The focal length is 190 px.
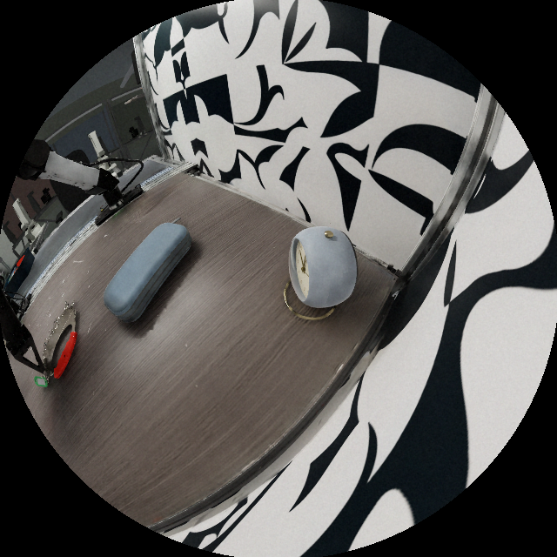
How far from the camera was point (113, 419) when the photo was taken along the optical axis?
149mm

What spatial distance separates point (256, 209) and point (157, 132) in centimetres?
72.1

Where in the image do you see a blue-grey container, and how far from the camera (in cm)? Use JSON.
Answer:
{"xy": [142, 271], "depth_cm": 24.3}

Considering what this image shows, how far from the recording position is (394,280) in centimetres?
26.1

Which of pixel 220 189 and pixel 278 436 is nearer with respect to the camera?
pixel 278 436

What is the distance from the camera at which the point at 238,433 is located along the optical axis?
0.160 meters

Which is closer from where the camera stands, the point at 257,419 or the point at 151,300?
the point at 257,419

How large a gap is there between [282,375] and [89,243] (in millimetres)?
632

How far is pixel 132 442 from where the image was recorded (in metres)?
0.136

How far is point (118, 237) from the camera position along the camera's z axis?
369 millimetres

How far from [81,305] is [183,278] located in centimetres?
27.6

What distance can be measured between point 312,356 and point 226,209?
12.93 inches

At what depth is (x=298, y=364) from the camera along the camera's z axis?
205mm

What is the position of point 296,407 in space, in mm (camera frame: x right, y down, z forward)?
(19, 140, 177)

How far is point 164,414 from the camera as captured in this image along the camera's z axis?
16.7 centimetres

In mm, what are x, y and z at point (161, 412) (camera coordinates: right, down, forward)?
(-144, 164, 168)

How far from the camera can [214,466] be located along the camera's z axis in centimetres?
13.4

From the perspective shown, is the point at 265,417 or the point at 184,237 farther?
the point at 184,237
